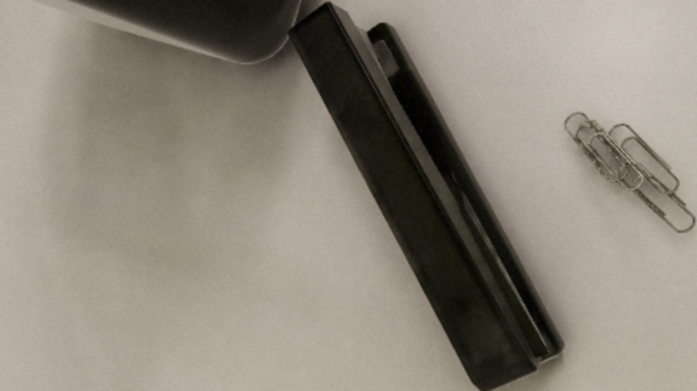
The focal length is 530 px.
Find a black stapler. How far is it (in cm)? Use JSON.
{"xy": [450, 249], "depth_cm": 19.5}
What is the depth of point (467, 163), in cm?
24.3
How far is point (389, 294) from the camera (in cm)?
25.2
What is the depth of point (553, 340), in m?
0.211
